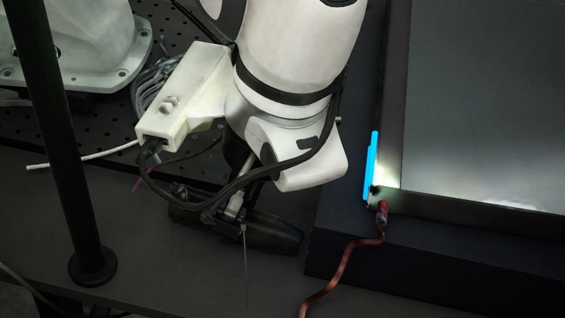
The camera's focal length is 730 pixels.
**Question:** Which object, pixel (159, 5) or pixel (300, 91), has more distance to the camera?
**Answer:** Pixel (159, 5).

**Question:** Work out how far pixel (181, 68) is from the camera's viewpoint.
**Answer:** 679 mm.

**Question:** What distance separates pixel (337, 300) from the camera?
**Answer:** 768 mm.

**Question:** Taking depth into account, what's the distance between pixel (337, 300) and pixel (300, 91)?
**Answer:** 279 mm.

